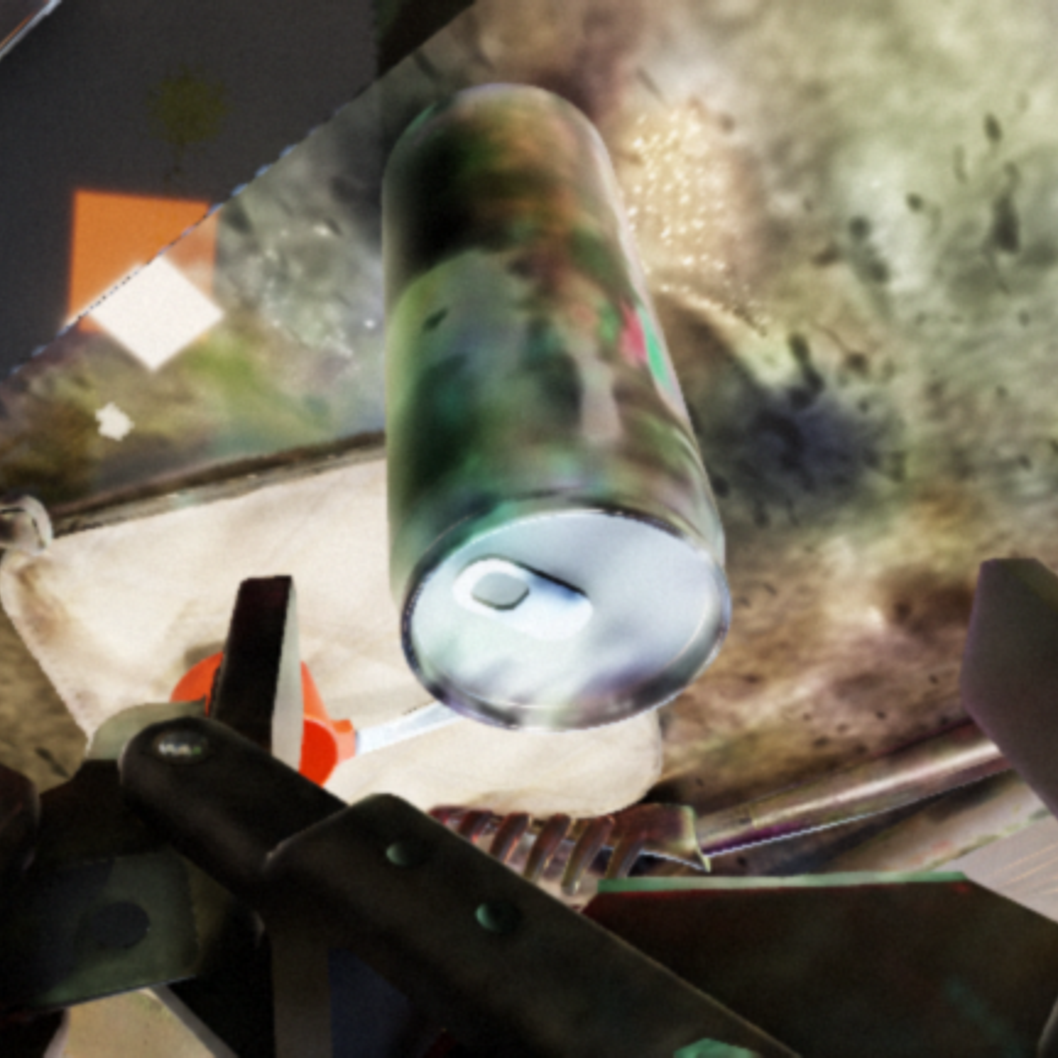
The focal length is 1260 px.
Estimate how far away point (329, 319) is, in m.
0.347
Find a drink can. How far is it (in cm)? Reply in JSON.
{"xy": [510, 591], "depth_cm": 20.5}
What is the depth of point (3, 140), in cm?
30.5
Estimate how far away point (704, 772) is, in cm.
49.0
